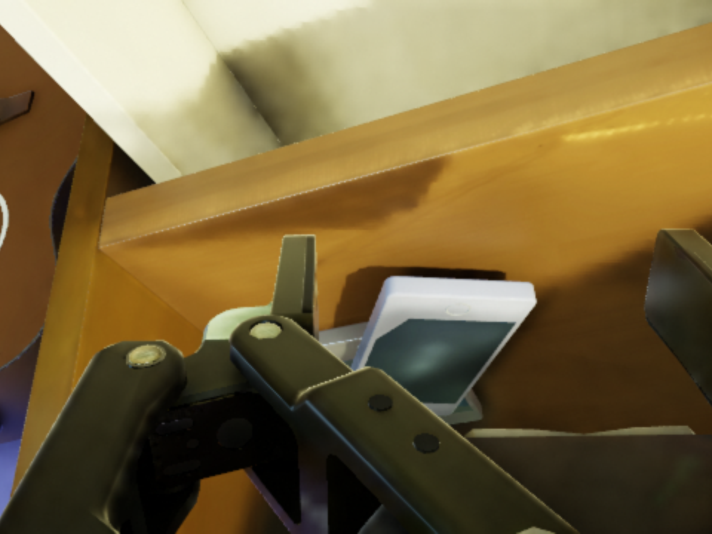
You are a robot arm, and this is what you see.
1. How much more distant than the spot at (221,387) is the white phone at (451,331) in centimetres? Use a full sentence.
Along the depth axis, the white phone at (451,331) lies beyond the spot at (221,387) by 15.9 centimeters.
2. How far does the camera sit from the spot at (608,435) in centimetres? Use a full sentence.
The scene depth at the spot at (608,435) is 9.9 centimeters.
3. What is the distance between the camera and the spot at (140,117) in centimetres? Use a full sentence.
The scene depth at the spot at (140,117) is 25.2 centimeters.
